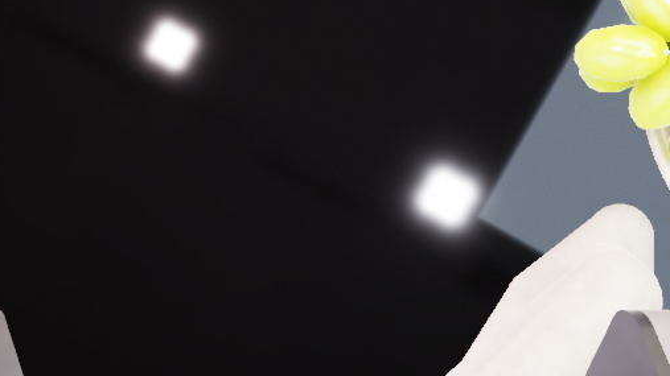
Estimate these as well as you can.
* **the spot at (638, 50) left/right of gripper:** right
* **the spot at (505, 374) left-right offset from the jaws (centimeters; count right as positive):** 5.1
* **TCP lateral offset to the spot at (654, 63) (centimeters; count right as positive):** 12.4
* **end effector to the spot at (654, 63) axial (centimeters):** 15.7
